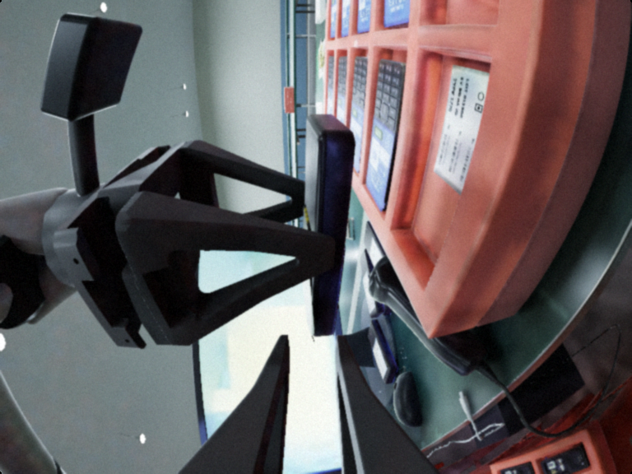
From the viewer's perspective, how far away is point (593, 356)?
0.483 m

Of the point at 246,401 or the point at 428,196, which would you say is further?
the point at 428,196

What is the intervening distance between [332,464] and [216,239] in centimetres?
47.9

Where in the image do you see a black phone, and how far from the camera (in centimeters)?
[320, 150], 8.8 centimeters

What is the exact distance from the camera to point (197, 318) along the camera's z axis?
0.330 ft

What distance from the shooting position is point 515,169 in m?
0.076

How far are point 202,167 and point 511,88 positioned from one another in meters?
0.144

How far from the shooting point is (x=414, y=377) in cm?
32.0

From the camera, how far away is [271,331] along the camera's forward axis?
443 mm

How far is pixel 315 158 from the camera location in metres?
0.095

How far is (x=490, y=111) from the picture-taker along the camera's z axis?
0.255ft

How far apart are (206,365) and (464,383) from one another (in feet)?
1.290

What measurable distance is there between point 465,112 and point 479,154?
36mm

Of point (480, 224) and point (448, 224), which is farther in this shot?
point (448, 224)

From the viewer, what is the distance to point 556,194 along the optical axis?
0.086 m

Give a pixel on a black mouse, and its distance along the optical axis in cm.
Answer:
[408, 416], 28.5 cm

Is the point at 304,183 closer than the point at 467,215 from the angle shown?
No

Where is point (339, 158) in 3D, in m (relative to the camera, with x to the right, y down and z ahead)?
(0.008, -0.027, 0.089)

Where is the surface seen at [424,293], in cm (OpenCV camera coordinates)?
(6.2, 3.2, 14.5)
